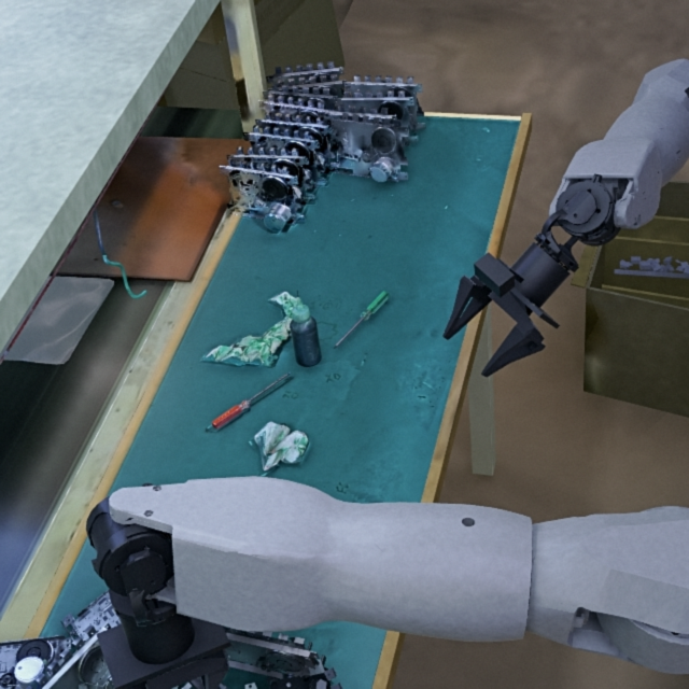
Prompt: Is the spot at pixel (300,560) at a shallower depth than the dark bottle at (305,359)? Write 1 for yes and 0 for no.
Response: 1

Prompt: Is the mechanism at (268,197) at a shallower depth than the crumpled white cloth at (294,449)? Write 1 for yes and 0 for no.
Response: 0

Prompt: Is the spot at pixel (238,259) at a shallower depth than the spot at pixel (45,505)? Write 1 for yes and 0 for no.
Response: 0

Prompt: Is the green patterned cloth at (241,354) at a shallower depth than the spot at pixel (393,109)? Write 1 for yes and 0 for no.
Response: 1

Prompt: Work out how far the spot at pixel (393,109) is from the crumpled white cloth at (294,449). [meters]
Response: 0.67

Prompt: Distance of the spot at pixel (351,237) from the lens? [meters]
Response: 1.93

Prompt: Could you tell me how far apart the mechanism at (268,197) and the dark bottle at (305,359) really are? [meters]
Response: 0.33

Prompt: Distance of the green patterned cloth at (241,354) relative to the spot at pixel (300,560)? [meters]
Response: 0.76

